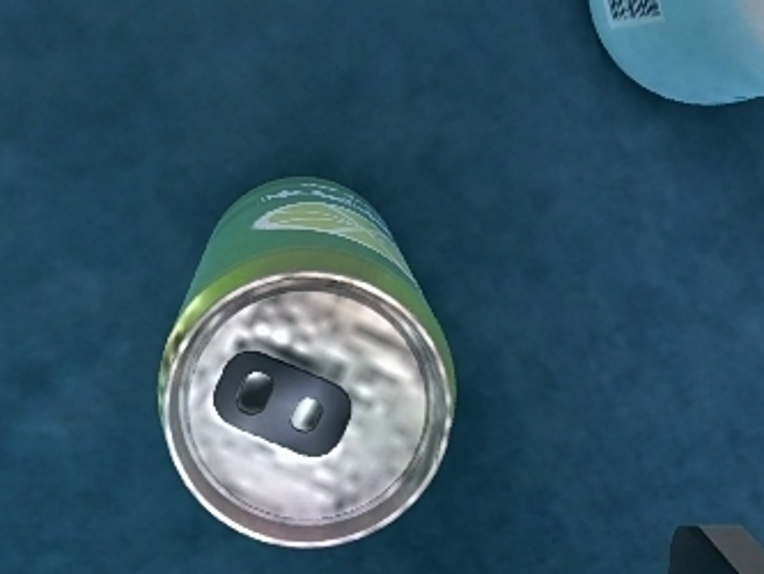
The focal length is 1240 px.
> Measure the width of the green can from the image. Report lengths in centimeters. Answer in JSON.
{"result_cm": 5.3}
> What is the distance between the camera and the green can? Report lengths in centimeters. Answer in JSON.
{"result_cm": 22.5}
